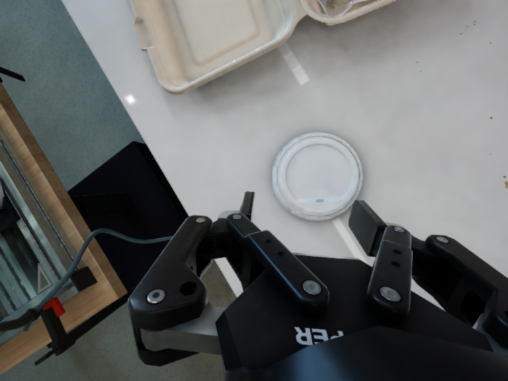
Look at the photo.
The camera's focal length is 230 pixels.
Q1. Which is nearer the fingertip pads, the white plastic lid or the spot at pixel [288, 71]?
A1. white plastic lid

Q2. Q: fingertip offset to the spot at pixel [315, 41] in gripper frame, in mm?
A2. 23 right, then 129 up, then 120 forward

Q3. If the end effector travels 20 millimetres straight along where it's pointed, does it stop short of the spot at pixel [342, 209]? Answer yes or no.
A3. Yes

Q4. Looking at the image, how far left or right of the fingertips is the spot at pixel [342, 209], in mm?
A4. 51 right

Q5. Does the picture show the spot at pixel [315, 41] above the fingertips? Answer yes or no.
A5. Yes

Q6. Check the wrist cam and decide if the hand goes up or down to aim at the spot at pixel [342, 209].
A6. down

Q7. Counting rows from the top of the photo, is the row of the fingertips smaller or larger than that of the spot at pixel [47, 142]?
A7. Larger

